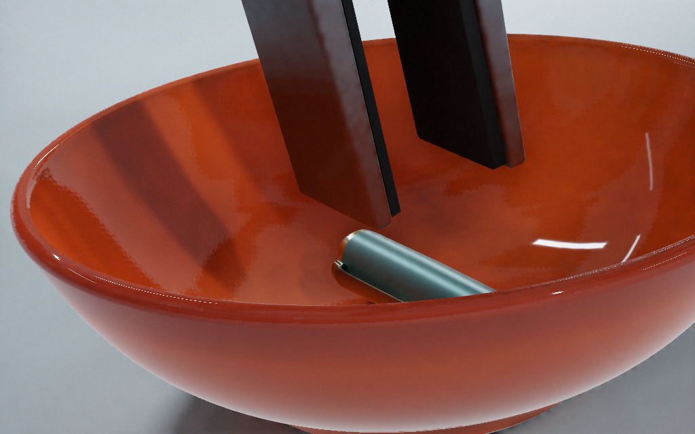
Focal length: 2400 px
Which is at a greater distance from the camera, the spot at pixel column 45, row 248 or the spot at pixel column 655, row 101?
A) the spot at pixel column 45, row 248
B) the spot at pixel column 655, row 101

B

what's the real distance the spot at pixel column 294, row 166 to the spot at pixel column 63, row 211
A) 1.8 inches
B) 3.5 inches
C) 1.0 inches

A

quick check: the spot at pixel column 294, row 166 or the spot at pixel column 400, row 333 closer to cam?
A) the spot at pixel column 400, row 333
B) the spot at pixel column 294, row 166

A

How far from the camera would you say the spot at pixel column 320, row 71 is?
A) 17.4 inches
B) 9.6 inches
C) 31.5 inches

A

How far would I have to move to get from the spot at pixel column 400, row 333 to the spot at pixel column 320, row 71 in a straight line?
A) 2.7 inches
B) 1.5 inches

A

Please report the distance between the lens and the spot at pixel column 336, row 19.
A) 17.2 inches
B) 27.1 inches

A

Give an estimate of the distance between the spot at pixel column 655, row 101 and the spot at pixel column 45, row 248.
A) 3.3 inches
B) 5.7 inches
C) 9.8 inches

B

